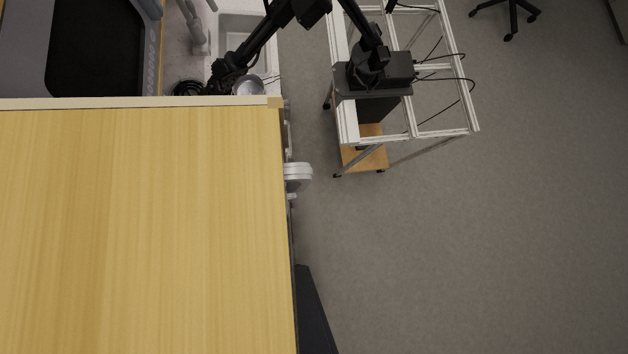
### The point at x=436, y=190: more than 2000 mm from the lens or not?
nope

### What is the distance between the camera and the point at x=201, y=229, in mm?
Estimated at 143 mm.

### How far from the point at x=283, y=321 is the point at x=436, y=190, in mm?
Around 1488 mm.

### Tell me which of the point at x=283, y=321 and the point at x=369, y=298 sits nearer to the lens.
That would be the point at x=283, y=321.

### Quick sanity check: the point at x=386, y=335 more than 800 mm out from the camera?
yep

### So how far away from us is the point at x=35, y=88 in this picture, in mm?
183 mm.

